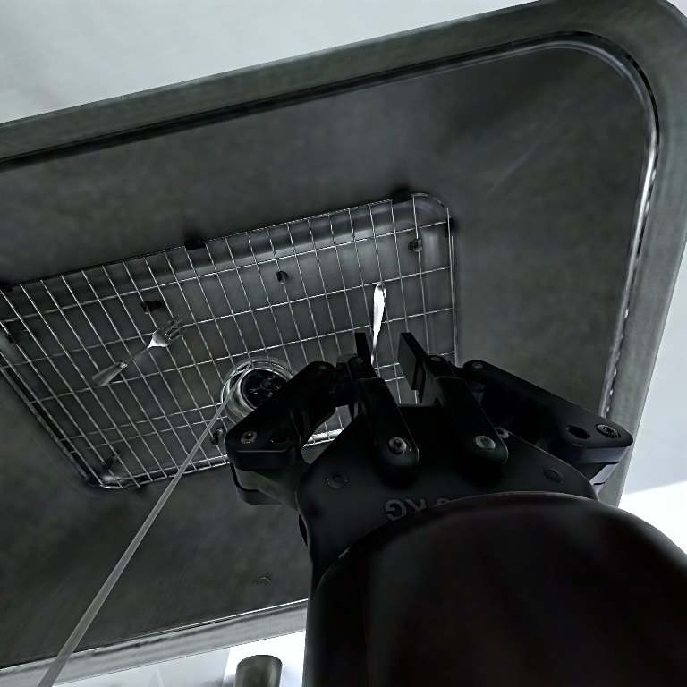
How far ahead along the tool axis is the small steel fork at (157,335) from the TCP?
Options: 27 inches | 7 inches | 14 inches | 4 inches

7 inches

Ignoring left-right and up-down, how far ahead of the fingers along the approach axis is pixel (587,114)?
Options: 4 inches | 2 inches

2 inches

For alignment with pixel (610,114), how should the TCP move across and up or down in its own frame?
Options: left 5 inches, up 5 inches | left 5 inches, down 5 inches | right 5 inches, up 5 inches | right 5 inches, down 5 inches

right 5 inches, up 5 inches

Distance, please: fingertips to pixel (609,153).
Options: 8 inches | 12 inches

8 inches

Measure the sideways offset of the small steel fork at (157,335) from the jaws.
Options: left 11 inches | right 11 inches

left 11 inches

I'm aiming for pixel (587,114): left or right from here?
Options: right | left

right

